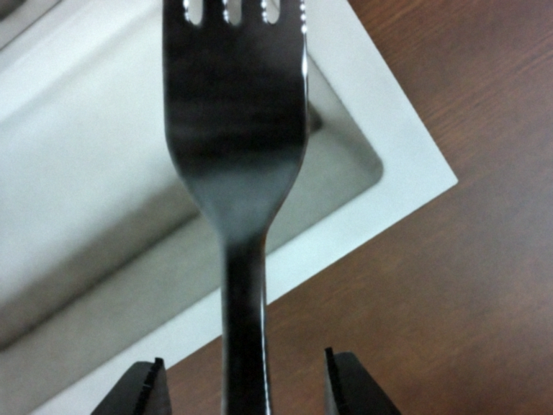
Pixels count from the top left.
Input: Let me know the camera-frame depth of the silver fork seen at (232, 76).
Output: about 10.8 cm
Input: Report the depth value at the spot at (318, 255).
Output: about 20.7 cm
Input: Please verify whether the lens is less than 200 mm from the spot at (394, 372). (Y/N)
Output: N
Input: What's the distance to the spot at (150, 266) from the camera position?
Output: about 24.6 cm
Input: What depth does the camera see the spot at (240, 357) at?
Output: about 10.2 cm
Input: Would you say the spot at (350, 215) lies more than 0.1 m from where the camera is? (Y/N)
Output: Y
